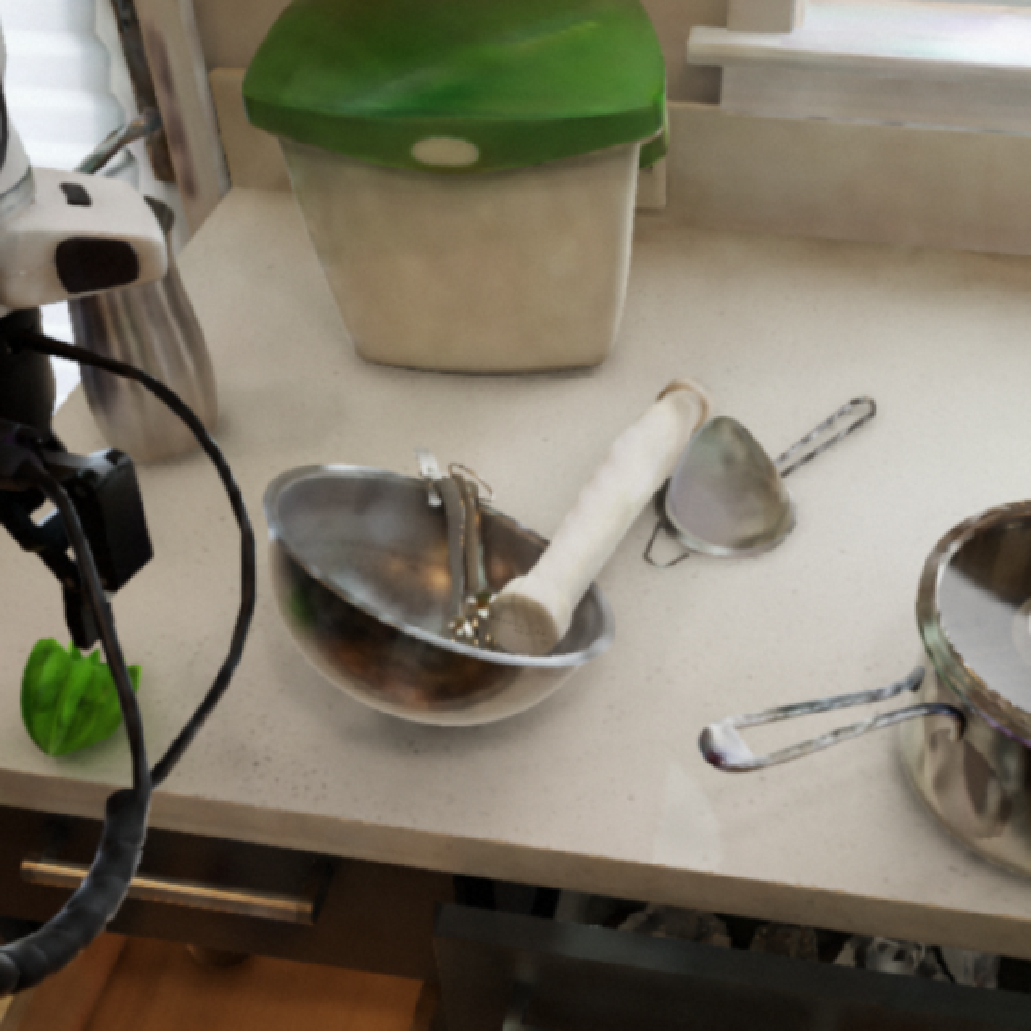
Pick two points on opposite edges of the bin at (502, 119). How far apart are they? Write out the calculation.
Actual size ≈ 23.0 cm
Edges: (287, 170), (639, 170)
Size in the image = 639 − 287 = 352 px
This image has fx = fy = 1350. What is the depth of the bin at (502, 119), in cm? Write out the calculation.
Depth = focal length × actual size / size in the image = 1350 × 23.0 / 352 = 88.2 cm
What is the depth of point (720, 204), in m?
1.126
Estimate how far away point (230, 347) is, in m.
1.011
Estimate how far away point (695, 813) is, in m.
0.697
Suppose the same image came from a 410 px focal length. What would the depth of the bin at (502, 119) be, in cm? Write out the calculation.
Depth = focal length × actual size / size in the image = 410 × 23.0 / 352 = 26.8 cm
